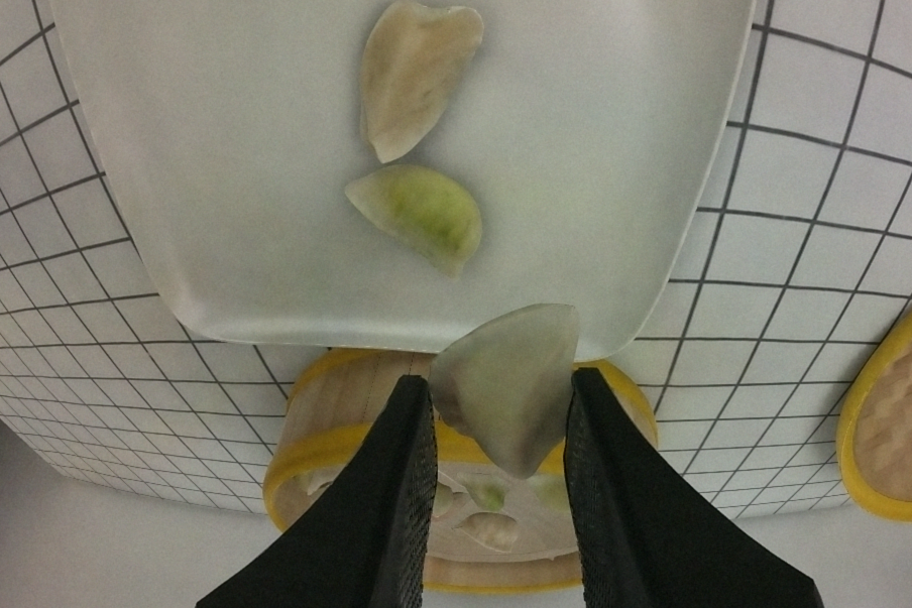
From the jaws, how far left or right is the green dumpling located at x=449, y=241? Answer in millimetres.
18 left

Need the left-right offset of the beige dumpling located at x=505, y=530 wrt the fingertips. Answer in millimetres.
4 right

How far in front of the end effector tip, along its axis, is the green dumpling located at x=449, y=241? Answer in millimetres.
75

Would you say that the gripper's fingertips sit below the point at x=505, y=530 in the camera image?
no

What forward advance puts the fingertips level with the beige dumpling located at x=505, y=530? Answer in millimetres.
106

